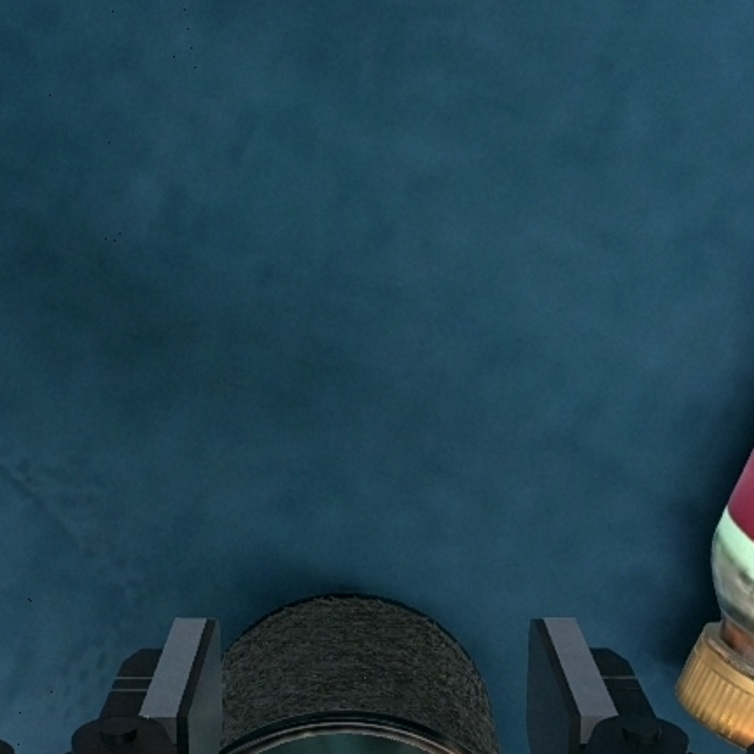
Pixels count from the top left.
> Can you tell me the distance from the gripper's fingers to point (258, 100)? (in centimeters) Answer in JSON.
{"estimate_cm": 18.2}
